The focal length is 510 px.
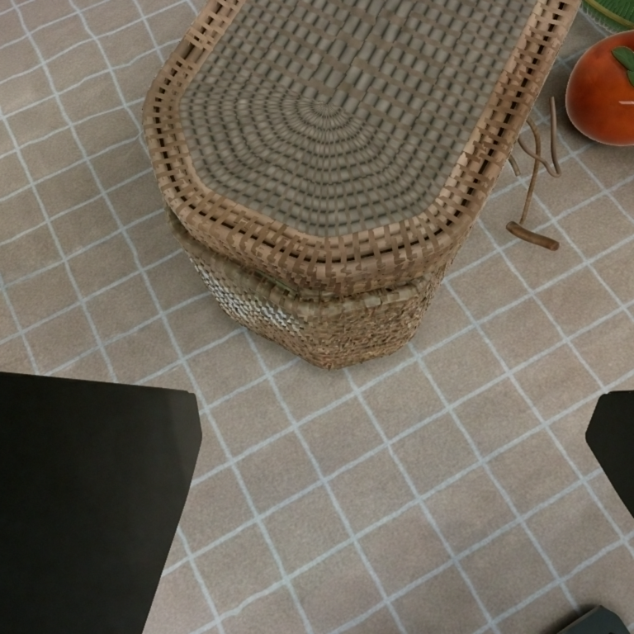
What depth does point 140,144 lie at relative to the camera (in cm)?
41.9

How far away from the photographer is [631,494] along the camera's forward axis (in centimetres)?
8.6

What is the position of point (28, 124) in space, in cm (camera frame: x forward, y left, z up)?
(43.1, 24.3, 16.2)

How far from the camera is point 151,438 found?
0.07 metres

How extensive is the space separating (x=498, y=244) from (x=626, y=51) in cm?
15.6

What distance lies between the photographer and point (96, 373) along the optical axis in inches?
14.11

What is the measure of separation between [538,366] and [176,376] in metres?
0.25

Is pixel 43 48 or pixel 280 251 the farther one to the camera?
pixel 43 48

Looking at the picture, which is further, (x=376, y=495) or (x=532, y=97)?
(x=376, y=495)

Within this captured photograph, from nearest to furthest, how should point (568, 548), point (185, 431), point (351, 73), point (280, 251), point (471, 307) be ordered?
point (185, 431) < point (280, 251) < point (351, 73) < point (568, 548) < point (471, 307)

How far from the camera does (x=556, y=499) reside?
0.32 meters

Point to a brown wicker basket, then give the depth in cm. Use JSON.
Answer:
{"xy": [356, 202], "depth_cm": 23.0}

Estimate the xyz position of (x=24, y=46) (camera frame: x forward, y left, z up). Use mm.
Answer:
(459, 262, 242)

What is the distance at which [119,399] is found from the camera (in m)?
0.06

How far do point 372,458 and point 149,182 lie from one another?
271 millimetres

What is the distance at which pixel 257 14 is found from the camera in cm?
26.2

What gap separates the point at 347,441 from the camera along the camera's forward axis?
0.34 meters

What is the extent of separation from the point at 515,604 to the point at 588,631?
39mm
